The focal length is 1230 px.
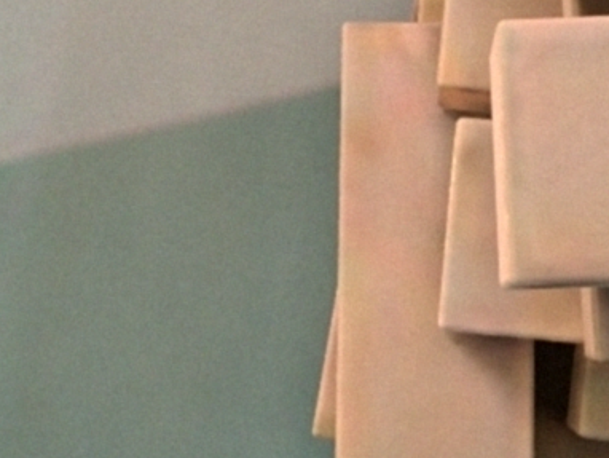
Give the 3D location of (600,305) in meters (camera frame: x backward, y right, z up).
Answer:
(-0.124, 0.030, -0.008)

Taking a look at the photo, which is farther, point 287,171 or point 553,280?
point 287,171

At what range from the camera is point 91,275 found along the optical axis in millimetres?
206

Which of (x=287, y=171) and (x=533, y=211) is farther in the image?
(x=287, y=171)

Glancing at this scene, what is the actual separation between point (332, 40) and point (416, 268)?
0.205ft

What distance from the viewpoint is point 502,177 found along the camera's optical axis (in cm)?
11.1

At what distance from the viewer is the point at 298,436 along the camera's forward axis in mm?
200

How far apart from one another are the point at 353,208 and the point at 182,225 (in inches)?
2.17

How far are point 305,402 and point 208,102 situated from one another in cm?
5.2

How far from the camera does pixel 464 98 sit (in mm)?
147

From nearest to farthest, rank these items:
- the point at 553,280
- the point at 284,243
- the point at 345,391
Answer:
the point at 553,280, the point at 345,391, the point at 284,243

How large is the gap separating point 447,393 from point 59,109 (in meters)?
0.090

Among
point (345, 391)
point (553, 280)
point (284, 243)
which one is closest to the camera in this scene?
point (553, 280)

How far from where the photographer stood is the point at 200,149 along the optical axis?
0.675ft

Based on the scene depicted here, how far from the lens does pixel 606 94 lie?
0.361ft

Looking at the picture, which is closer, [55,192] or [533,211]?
[533,211]

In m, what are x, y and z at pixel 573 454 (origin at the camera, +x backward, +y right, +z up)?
(-0.166, 0.036, -0.031)

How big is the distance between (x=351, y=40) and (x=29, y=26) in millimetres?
74

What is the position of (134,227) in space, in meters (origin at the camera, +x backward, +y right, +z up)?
(-0.206, -0.028, 0.000)

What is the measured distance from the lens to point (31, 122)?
0.685ft

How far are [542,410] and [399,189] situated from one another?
0.124ft

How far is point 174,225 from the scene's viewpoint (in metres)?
0.205

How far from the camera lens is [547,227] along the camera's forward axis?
0.360 ft
